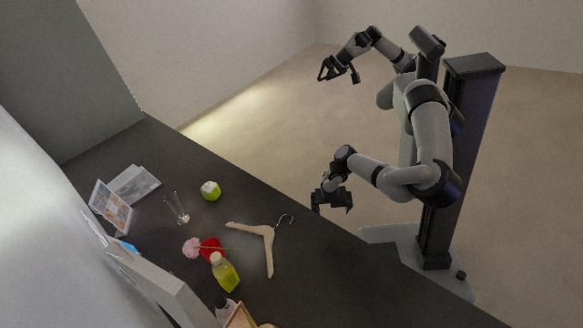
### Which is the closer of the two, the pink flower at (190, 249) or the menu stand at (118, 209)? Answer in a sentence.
That would be the pink flower.

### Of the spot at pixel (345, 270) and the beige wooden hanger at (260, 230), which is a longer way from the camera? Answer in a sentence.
That would be the beige wooden hanger at (260, 230).

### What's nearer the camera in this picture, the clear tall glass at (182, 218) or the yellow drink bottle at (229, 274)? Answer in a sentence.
The closer one is the yellow drink bottle.

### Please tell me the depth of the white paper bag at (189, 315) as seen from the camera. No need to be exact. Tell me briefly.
About 64cm from the camera.

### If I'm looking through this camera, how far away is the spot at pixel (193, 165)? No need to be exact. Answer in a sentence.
The depth is 152cm.

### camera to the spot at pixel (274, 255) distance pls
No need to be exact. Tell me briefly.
103cm from the camera.

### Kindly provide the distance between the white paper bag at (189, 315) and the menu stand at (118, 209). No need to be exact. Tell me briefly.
~81cm

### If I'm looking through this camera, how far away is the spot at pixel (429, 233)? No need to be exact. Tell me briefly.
About 130cm.

